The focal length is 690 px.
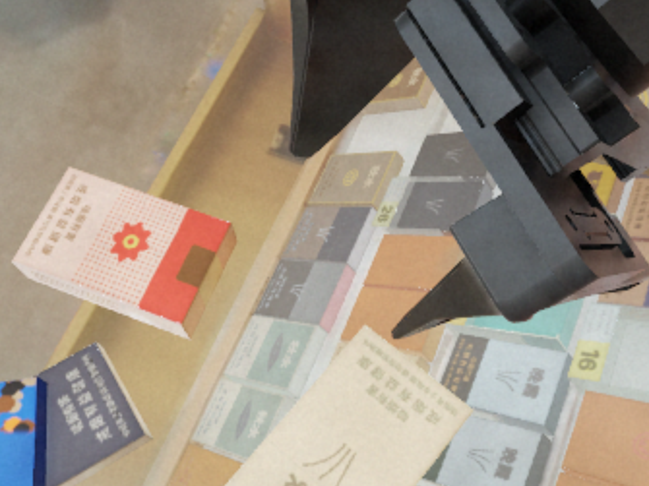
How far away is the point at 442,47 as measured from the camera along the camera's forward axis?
0.13 meters

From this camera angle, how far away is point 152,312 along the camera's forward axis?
29.6 cm

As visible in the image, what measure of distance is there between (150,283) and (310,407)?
8.9 cm

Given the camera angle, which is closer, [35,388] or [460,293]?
[460,293]

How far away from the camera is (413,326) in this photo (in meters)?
0.21

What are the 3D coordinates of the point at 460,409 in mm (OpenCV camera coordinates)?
(56, 69, 283)

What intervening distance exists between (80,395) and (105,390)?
0.035 feet

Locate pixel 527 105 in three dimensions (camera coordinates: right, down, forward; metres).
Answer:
(0.035, -0.024, 0.121)

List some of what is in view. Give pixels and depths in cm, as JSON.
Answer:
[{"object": "beige cigarette pack", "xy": [345, 469], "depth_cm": 27.3}, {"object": "dark blue pack", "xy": [88, 425], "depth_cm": 28.4}]

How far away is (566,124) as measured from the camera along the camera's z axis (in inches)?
4.72

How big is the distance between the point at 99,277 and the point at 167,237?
0.04 meters

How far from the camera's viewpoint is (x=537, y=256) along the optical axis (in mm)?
116

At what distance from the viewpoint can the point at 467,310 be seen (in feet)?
0.57

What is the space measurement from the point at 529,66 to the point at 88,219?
24.1 cm

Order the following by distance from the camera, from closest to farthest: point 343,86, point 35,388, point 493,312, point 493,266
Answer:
point 493,266, point 493,312, point 343,86, point 35,388

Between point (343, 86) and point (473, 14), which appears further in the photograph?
point (343, 86)

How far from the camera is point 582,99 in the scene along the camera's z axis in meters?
0.12

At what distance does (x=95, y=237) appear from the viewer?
311 mm
